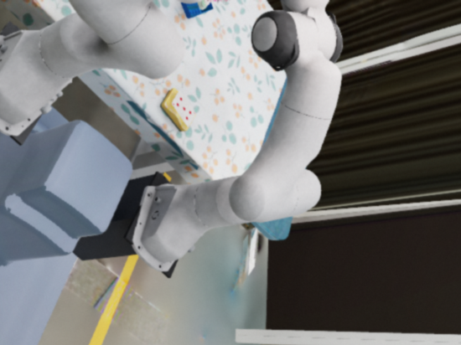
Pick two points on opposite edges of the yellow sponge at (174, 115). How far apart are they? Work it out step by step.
True span: about 10.2 cm
Edge pixels: (167, 92), (179, 130)
Span in the image = sqrt((179 - 167)^2 + (130 - 92)^2) = 40 px
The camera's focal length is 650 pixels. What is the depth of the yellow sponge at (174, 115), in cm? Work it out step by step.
Distance from the camera = focal length * true span / span in the image = 650 * 10.2 / 40 = 165.7 cm
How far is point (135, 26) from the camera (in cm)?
111.4
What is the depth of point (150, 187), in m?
1.589
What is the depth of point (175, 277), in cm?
265.5
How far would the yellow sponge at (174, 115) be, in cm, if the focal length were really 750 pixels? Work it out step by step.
Distance from the camera = focal length * true span / span in the image = 750 * 10.2 / 40 = 191.2 cm
